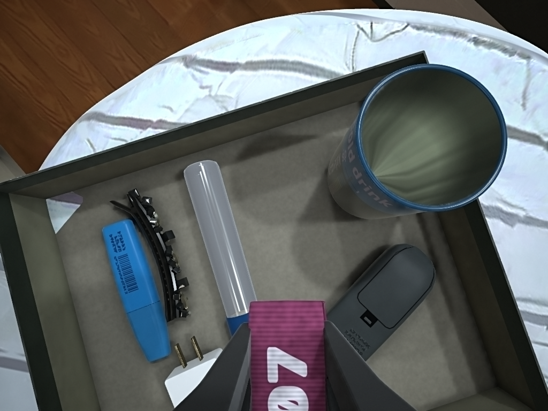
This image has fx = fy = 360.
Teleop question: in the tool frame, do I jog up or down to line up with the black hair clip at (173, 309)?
down
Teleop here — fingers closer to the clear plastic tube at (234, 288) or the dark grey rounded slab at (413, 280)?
the clear plastic tube
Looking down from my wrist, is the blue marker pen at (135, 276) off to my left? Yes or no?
yes
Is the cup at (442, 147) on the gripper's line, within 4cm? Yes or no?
no
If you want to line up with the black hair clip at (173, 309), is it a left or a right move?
left
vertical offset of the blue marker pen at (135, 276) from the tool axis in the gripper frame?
7.1cm down
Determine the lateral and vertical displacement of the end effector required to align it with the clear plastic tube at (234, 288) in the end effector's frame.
3.1cm to the left, 7.2cm down
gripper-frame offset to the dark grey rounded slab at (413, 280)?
9.3cm to the right, 6.9cm down, 12.4cm forward
